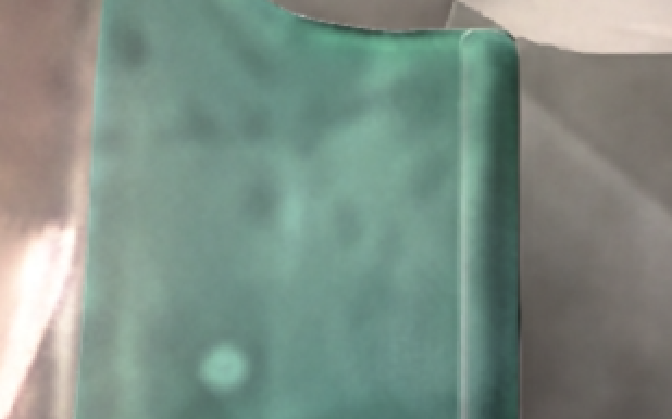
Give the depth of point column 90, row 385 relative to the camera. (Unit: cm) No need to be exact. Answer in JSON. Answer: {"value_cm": 17}
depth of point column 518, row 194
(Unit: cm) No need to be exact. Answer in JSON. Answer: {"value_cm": 16}
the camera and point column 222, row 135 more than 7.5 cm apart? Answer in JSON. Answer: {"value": true}
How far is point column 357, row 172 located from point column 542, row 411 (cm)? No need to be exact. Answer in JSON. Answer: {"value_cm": 9}
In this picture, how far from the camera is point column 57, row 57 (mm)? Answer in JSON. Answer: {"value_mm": 183}
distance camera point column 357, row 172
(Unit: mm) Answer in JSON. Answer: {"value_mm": 168}
